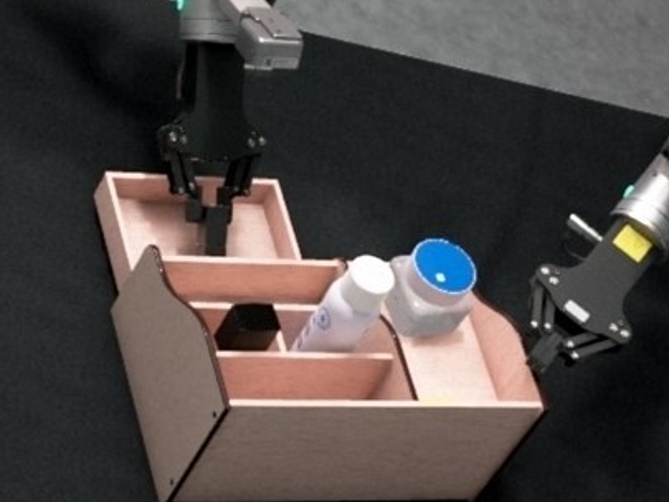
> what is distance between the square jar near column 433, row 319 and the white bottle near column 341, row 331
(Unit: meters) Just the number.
0.12
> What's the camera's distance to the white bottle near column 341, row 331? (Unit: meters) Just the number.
2.07
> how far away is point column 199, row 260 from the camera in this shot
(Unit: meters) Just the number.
2.13
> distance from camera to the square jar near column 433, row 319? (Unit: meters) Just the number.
2.16
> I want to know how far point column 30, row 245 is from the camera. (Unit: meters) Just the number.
2.19
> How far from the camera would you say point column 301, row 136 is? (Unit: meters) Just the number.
2.39
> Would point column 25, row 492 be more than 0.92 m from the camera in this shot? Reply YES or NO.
YES.
